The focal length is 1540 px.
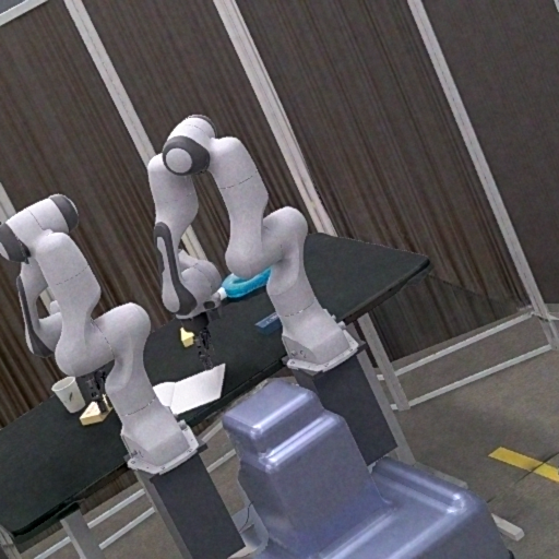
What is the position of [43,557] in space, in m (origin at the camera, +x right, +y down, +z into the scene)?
(-0.793, 0.932, 5.174)

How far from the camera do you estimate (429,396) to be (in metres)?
5.259

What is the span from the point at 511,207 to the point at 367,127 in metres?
0.539

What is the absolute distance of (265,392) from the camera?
13.030 ft

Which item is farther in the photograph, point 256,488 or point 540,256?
point 540,256

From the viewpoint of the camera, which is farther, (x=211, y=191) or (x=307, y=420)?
(x=211, y=191)

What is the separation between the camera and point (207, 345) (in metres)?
4.217

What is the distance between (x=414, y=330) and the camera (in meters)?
5.178

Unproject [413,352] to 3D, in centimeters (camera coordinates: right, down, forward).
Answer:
(45.1, 24.5, 520.6)

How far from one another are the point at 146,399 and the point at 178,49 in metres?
1.466

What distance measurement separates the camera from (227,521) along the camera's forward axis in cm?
403.5

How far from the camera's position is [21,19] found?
495.1 cm

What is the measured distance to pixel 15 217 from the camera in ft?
12.543

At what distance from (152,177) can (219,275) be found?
33.5cm

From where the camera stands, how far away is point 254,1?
476.0 cm

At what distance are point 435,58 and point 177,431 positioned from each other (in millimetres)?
1621

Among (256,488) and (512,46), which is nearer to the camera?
(256,488)
